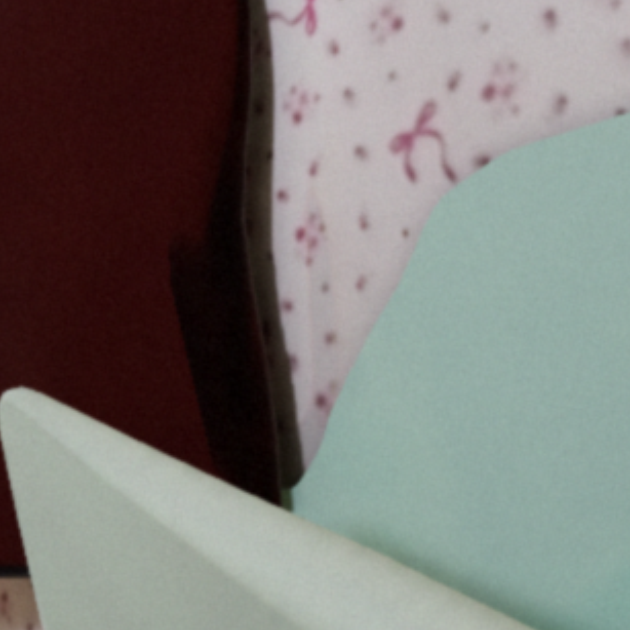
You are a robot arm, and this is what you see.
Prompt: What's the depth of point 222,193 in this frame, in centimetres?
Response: 28.0 centimetres

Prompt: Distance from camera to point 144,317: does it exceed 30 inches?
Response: no

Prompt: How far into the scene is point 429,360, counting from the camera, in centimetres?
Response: 24.5 centimetres

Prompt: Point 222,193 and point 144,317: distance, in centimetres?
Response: 5.3 centimetres

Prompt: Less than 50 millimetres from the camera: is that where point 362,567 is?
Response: no

